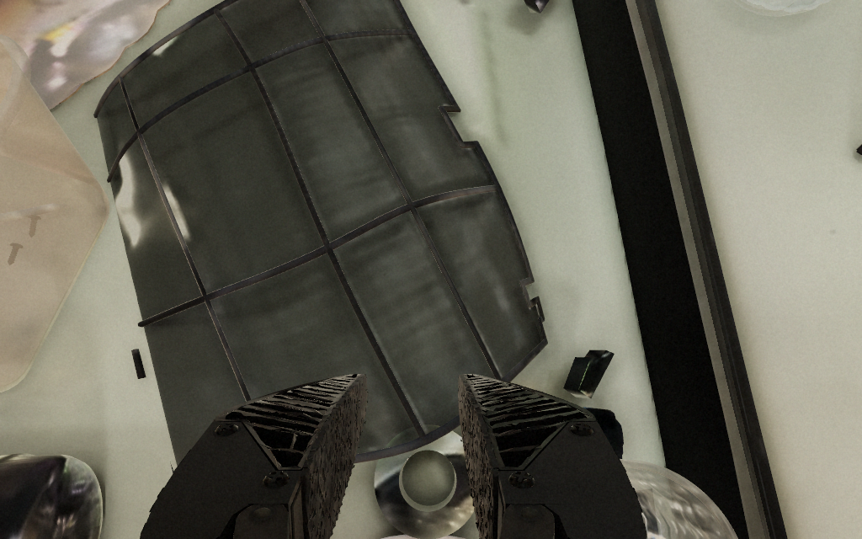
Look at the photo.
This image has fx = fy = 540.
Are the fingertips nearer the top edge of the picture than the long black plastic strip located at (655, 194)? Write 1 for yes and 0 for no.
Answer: 0.
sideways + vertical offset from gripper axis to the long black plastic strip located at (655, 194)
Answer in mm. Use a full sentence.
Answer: It's 127 mm to the right and 54 mm up in the gripper's frame.
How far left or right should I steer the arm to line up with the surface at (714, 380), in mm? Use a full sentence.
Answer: Taken left-right from the claw, the surface at (714, 380) is located 137 mm to the right.
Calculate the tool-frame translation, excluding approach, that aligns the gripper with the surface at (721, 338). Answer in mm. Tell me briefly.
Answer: Move 158 mm to the right and 19 mm down.
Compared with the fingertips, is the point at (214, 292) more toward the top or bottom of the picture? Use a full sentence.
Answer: The point at (214, 292) is nearer the top of the picture than the fingertips.
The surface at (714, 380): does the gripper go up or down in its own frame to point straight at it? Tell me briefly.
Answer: The gripper should go down.
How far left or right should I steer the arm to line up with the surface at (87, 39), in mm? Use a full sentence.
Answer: Taken left-right from the claw, the surface at (87, 39) is located 228 mm to the left.
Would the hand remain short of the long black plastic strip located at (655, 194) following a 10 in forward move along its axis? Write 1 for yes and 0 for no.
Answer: 0
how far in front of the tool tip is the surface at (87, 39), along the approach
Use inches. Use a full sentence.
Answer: The approach-axis offset between the TCP and the surface at (87, 39) is 9.0 in.
